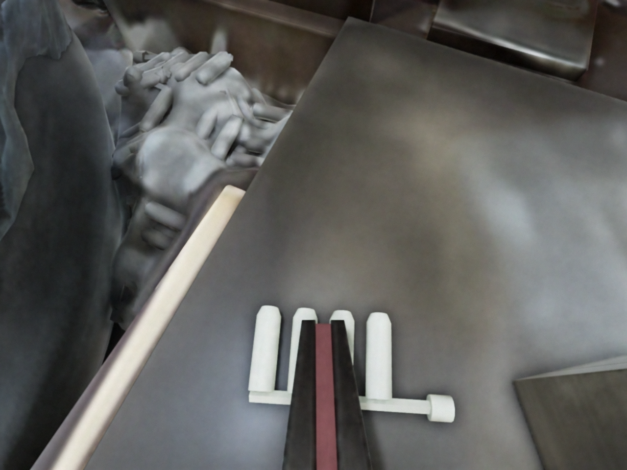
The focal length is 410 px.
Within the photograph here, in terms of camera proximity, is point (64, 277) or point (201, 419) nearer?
point (201, 419)

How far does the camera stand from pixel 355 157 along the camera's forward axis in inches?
6.91

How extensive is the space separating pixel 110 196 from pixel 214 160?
5.6 centimetres

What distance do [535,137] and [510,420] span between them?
0.118 m

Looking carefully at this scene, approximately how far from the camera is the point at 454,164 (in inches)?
6.86

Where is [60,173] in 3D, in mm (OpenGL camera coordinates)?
(-99, 24, -159)

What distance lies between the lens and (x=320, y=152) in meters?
0.177

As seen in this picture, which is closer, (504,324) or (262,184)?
(504,324)

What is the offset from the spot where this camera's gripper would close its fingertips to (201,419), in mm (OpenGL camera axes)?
(-41, -27, -10)

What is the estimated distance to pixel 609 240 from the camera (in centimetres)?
16.1

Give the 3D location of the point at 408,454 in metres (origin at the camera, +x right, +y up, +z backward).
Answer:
(0.031, -0.072, -0.133)

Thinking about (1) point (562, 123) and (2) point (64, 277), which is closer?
(2) point (64, 277)

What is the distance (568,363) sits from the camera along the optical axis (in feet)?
0.470

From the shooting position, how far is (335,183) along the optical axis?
17.1 centimetres

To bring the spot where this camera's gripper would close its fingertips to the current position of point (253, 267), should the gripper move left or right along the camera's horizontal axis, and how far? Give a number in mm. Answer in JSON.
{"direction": "left", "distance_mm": 26}

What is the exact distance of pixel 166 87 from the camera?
21.8 cm

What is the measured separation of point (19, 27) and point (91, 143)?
0.061 meters

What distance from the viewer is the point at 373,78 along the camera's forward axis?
0.192m

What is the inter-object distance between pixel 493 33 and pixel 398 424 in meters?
0.183

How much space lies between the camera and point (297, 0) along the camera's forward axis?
0.690 ft

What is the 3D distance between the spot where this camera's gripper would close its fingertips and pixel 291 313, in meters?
0.026

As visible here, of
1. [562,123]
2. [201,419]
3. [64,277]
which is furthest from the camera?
[562,123]

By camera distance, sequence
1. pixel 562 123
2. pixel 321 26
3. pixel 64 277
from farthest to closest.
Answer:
1. pixel 321 26
2. pixel 562 123
3. pixel 64 277

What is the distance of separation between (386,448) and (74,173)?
16.0cm

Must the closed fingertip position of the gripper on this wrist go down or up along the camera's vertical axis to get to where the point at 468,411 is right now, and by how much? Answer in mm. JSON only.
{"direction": "down", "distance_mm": 24}

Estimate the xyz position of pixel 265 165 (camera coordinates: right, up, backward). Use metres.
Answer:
(-0.021, 0.030, -0.174)

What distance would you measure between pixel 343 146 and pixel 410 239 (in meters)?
0.050
